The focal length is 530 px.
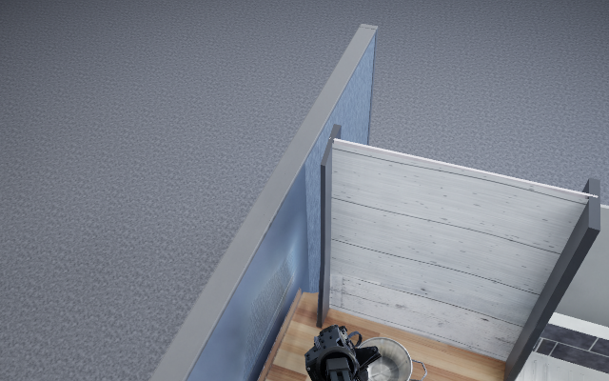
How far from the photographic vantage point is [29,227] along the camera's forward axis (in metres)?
1.978

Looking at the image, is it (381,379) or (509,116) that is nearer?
(381,379)

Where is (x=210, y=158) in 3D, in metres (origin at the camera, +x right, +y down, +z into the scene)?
(-0.388, -0.132, 2.215)

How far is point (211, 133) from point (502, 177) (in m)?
1.799

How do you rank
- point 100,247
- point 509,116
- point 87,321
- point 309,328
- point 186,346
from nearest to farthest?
point 186,346 → point 309,328 → point 87,321 → point 100,247 → point 509,116

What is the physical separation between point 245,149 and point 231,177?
17.6 centimetres

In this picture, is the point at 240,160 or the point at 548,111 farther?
the point at 548,111

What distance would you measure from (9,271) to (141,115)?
0.900 metres

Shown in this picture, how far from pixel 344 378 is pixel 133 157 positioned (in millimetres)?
1842

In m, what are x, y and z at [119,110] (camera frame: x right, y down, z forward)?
(-0.853, -0.371, 2.466)

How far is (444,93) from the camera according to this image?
2.485 m

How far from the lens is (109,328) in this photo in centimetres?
167.4

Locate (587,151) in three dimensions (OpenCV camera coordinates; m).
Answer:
(1.154, -0.157, 2.181)

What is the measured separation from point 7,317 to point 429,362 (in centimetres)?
140.9

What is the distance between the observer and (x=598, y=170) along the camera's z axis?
2.106 m

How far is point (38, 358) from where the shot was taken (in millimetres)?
1608

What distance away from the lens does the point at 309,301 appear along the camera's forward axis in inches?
40.34

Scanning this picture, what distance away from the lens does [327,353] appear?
0.639 m

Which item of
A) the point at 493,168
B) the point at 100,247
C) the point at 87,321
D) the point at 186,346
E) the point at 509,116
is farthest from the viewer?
the point at 509,116

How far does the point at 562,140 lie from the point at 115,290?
184.7cm

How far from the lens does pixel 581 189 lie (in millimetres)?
2037

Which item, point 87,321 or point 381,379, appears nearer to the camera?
point 381,379

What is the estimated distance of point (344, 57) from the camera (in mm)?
1188
